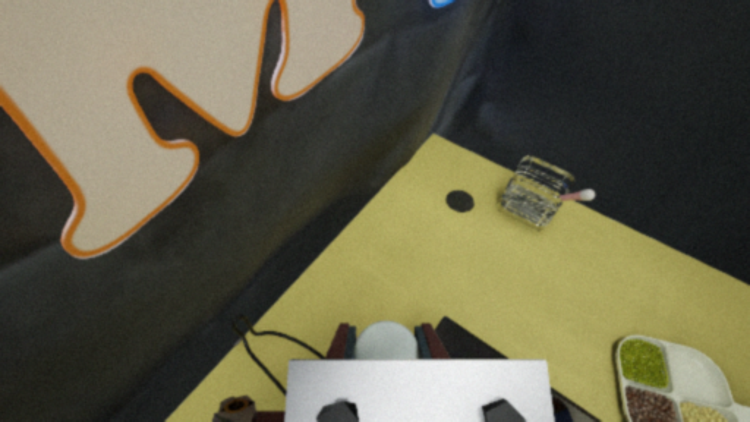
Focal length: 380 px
Edge to edge, the silver wire basket near x=531, y=220 spans 108 mm.
The distance from the camera to the silver wire basket near x=531, y=220 is 766 mm.
